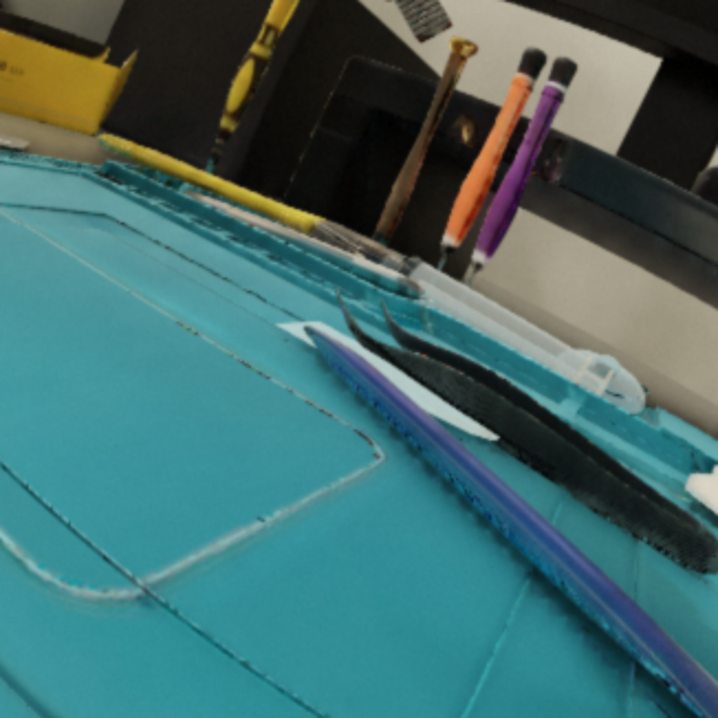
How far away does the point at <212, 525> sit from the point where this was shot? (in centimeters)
8

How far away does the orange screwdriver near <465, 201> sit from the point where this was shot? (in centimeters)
28

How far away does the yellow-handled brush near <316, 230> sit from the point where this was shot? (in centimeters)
28

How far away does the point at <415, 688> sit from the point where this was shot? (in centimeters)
6

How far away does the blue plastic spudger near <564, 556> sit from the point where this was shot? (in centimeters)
9

